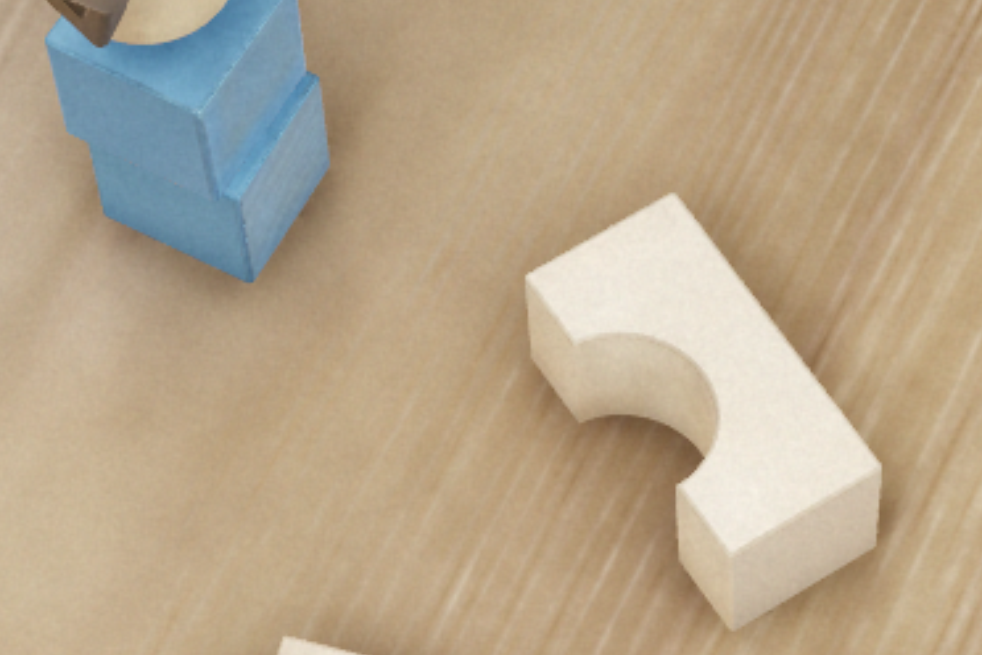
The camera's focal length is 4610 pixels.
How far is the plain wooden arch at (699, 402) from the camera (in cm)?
75.2
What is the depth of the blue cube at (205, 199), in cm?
80.1
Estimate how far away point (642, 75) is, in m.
0.81
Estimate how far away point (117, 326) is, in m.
0.78
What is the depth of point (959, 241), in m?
0.79
